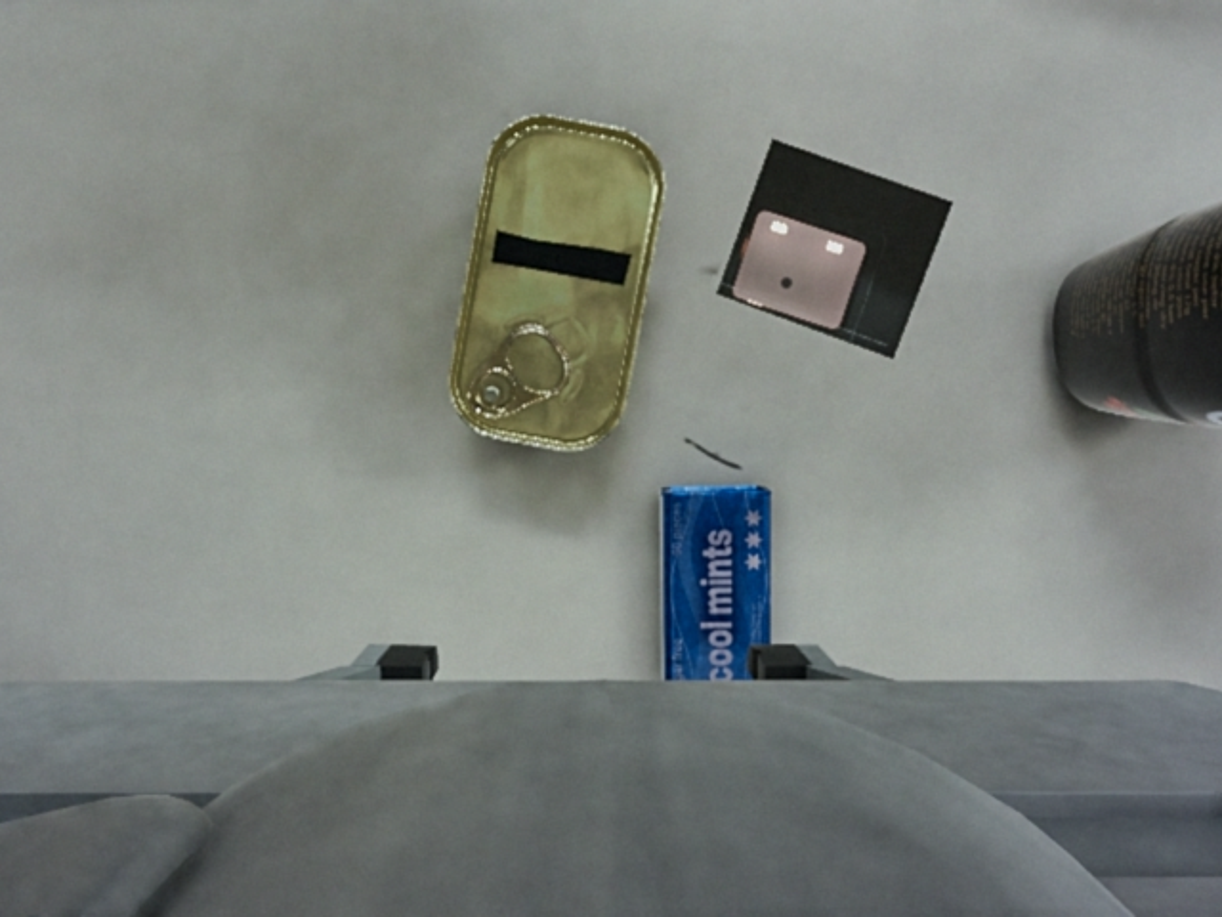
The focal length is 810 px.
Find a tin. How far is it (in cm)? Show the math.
Location: (577, 304)
Edges: (525, 445), (585, 120)
Apparent span = √((585 - 525)² + (445 - 120)²) = 330 px
Actual span ≈ 10.1 cm
Distance = focal length × actual span / apparent span = 810 × 10.1 / 330 = 24.8 cm
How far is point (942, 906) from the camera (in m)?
0.03
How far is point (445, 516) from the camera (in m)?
0.30
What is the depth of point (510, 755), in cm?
4.1
